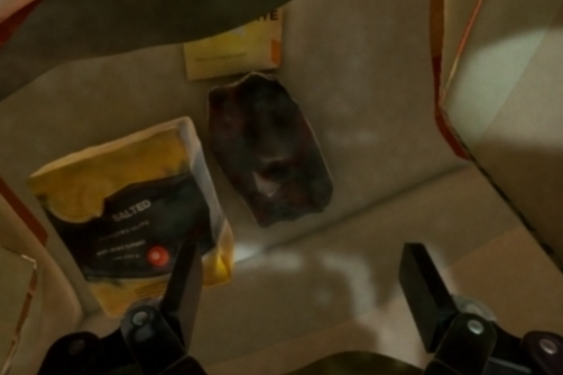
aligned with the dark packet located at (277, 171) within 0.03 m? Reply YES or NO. NO
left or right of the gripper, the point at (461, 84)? right
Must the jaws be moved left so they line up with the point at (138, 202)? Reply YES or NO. YES
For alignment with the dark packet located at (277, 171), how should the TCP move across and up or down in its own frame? left 1.1 cm, then down 7.2 cm
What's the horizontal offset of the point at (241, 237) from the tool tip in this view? left 5.6 cm
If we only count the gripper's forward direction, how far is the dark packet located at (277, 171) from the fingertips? 19.0 cm
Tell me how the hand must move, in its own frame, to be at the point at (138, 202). left 12.5 cm, then down 6.0 cm, then forward 11.6 cm
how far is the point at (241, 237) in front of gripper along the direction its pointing 21.9 cm
